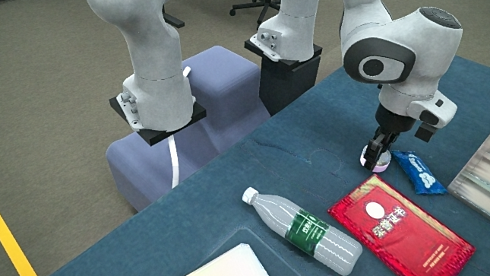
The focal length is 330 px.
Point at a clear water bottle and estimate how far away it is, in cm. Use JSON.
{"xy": [328, 239], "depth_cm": 55.6}
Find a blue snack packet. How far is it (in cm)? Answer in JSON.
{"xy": [425, 179], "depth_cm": 71.5}
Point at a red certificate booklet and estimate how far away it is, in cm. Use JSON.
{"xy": [422, 245], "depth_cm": 61.2}
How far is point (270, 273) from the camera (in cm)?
57.6
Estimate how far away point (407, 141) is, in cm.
82.5
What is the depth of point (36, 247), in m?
1.350
